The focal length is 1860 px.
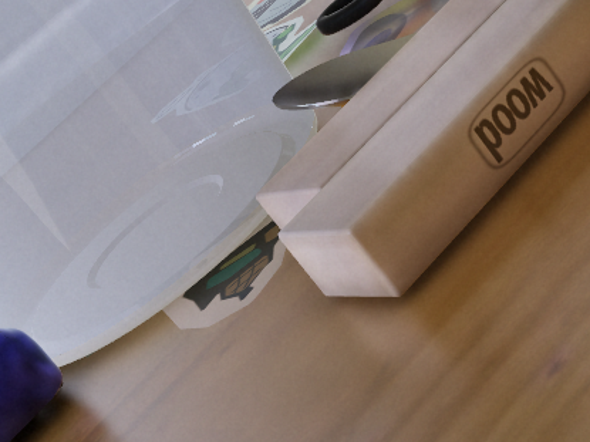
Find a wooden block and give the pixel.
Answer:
(546,57)

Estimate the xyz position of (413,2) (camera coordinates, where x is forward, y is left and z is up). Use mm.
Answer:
(437, -28, 52)

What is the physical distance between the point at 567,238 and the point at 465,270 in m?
0.021

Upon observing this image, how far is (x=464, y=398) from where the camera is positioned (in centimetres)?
25.4

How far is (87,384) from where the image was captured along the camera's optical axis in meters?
0.363

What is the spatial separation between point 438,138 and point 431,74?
0.032 metres

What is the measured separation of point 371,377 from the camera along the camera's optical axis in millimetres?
280

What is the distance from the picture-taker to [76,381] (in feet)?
1.211

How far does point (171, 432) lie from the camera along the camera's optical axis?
0.314 m

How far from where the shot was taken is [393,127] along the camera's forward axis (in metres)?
0.318

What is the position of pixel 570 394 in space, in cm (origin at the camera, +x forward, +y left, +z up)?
(23.6, -3.5, -2.2)

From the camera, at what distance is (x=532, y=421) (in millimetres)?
237

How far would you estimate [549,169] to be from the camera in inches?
11.81
